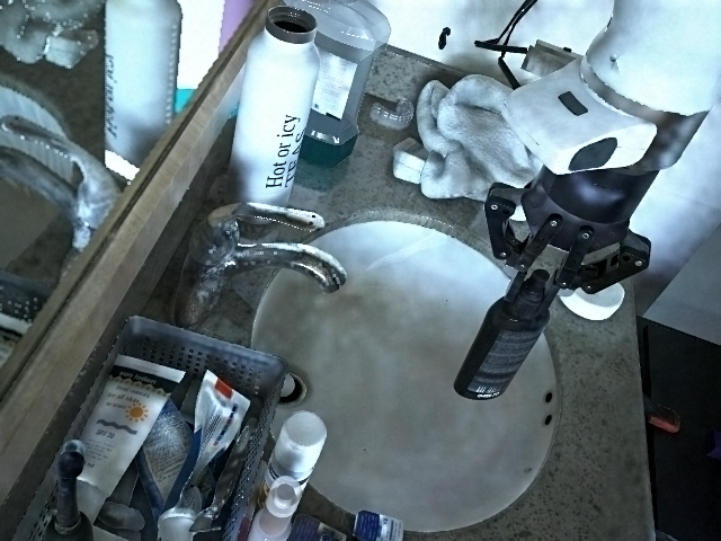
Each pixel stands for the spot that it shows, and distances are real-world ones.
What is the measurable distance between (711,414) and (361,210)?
1.772 ft

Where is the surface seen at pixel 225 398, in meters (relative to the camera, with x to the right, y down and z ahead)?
(-0.121, 0.115, 0.666)

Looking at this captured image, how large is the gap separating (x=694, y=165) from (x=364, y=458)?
66.3 cm

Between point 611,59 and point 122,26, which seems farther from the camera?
point 122,26

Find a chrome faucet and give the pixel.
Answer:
[212,249]

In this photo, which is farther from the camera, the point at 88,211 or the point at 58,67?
the point at 88,211

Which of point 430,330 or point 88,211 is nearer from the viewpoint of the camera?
point 88,211

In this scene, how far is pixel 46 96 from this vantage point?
41.8cm

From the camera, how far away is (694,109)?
452 millimetres

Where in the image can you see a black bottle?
[505, 346]

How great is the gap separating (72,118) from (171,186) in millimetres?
235

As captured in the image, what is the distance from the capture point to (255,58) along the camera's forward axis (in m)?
0.717

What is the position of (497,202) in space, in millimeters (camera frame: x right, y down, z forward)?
(105, -52, 571)

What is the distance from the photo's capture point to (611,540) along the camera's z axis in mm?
709

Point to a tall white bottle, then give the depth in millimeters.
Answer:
[263,121], 755 millimeters

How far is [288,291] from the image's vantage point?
0.935m

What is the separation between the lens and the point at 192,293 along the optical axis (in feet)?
2.489

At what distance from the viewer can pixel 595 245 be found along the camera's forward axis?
0.568m

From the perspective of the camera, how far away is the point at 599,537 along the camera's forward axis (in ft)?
2.325

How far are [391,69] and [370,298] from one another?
0.340m
